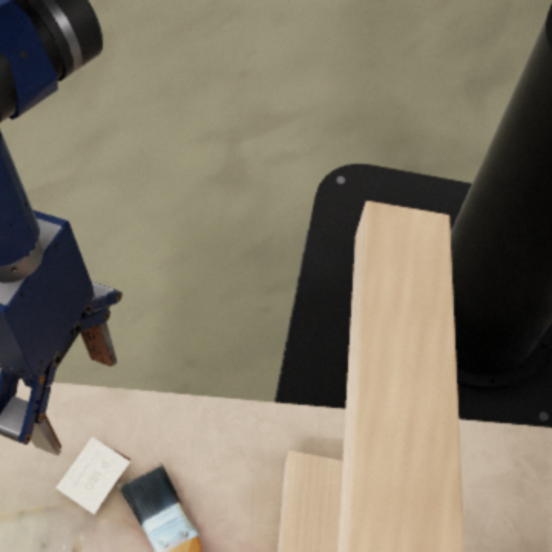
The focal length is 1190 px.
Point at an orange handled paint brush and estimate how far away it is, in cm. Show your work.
Location: (166, 535)
Opposite edges: (142, 526), (182, 506)
Size in pixels = √((182 - 142)² + (526 - 506)²) = 45 px
Real size ≈ 3.7 cm
Distance = focal length × real size / size in pixels = 1190 × 3.7 / 45 = 97.8 cm
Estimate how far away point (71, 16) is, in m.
0.65
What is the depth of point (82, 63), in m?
0.68
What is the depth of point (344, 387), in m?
1.55
